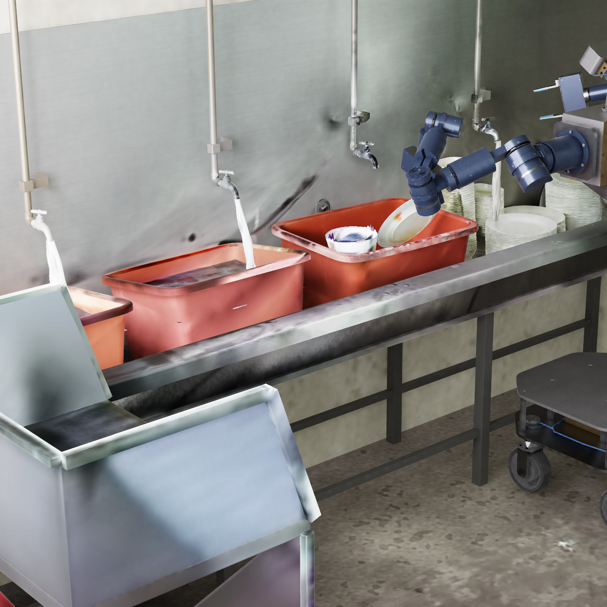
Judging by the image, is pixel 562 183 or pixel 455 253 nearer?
pixel 455 253

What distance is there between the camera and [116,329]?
3.995 m

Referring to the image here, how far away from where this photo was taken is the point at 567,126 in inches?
176.69

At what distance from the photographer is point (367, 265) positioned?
4514 millimetres

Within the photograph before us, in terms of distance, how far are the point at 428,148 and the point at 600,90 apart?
93.4 cm

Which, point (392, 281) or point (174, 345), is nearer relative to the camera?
point (174, 345)

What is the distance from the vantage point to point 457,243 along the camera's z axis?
472.5 centimetres

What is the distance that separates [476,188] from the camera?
5.364m

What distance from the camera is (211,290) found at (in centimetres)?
415.6

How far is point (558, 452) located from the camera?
15.519ft

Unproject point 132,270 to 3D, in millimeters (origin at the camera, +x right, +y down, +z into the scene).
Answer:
(-519, -101, 4435)

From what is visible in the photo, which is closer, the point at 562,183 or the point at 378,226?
the point at 378,226

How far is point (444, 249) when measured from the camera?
15.398 feet

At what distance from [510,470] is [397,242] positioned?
0.898 metres

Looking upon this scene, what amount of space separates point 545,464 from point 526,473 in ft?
0.239

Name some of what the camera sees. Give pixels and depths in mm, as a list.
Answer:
- white plate [543,226]: 5175 mm

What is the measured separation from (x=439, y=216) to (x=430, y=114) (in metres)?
0.507

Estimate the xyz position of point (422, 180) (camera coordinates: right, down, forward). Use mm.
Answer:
(349, -360, 4280)
